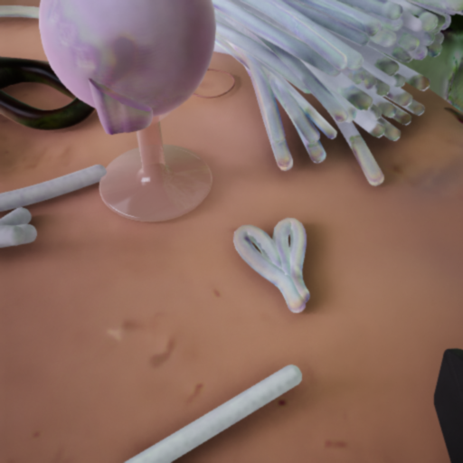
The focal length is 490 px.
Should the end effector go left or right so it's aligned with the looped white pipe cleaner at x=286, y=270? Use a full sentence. The side of the gripper that the looped white pipe cleaner at x=286, y=270 is on is the right.
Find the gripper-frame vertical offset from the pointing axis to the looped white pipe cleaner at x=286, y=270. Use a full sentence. In the gripper frame, the vertical correction needed to align with the looped white pipe cleaner at x=286, y=270 is 0.8 inches down.
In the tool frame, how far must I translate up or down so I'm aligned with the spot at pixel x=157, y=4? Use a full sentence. In gripper coordinates, the vertical correction needed to align with the spot at pixel x=157, y=4 is 2.6 inches up.
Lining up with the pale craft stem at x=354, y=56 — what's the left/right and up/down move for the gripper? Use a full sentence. The horizontal and vertical correction to target the pale craft stem at x=354, y=56 is 2.3 inches right and 1.8 inches up.
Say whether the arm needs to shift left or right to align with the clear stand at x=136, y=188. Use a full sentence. Relative to the gripper, the clear stand at x=136, y=188 is on the left.
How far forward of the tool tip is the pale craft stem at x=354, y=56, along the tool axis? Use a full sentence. Depth-wise, along the approach, the pale craft stem at x=354, y=56 lies in front of the fingers by 5.4 inches.
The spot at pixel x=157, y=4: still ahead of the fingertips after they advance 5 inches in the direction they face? no
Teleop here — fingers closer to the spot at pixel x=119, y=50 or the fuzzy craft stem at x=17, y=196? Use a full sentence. Checking the spot at pixel x=119, y=50 against the fuzzy craft stem at x=17, y=196, the one nearer my gripper is the spot at pixel x=119, y=50.
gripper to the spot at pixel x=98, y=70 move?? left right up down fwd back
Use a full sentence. Relative to the gripper's fingertips, the spot at pixel x=98, y=70 is positioned 1.3 inches left, 1.9 inches up and 3.2 inches forward.
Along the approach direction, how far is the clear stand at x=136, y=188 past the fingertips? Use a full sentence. The forward distance from the fingertips along the gripper's axis to the clear stand at x=136, y=188 is 4.8 inches.
